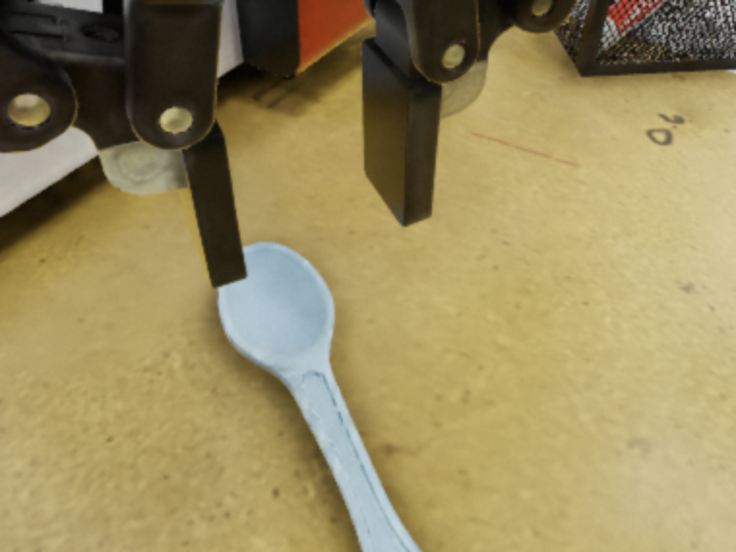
Input: So is the spot at column 444, row 504 further from the camera than 0.31 m, would you say? Answer in JSON.
Output: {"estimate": false}
Input: So is the spot at column 256, row 452 further from the camera than 0.28 m, would you say? Answer in JSON.
Output: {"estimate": false}
Input: So is the spot at column 487, row 111 further from the camera than 0.13 m, would you say? Answer in JSON.
Output: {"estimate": true}
